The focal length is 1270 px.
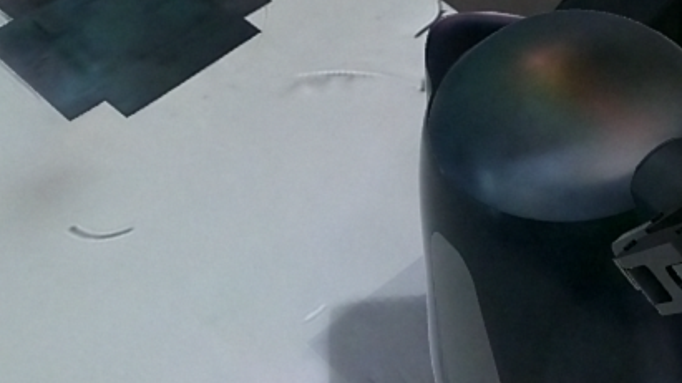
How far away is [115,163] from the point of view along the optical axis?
793 millimetres

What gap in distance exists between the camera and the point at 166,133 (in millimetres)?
803

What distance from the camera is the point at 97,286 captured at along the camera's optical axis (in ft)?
2.42

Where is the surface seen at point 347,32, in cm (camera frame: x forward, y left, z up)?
(83.9, -0.6, 10.2)

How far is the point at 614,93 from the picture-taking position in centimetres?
49.2

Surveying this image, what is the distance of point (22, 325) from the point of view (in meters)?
0.73

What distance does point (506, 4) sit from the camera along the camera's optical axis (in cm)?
193.1

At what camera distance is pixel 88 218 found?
0.77m

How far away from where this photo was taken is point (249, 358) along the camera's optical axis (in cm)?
69.0

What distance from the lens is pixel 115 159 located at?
31.28 inches
